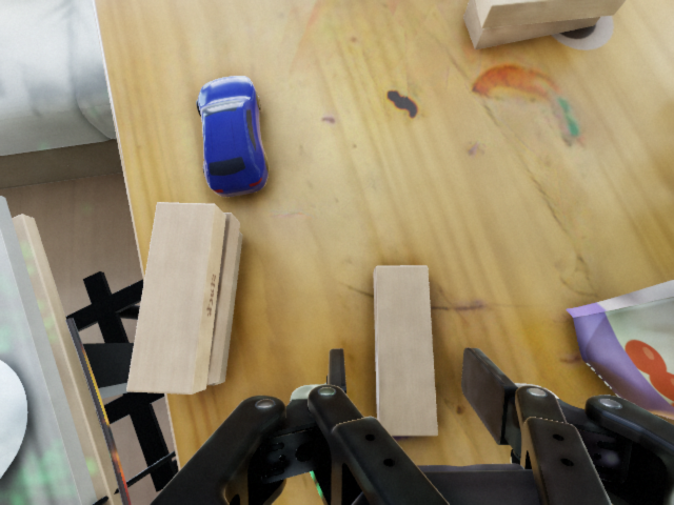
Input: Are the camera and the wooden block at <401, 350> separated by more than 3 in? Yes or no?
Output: Yes
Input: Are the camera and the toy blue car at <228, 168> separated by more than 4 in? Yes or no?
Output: Yes
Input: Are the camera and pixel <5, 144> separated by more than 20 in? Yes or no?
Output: Yes
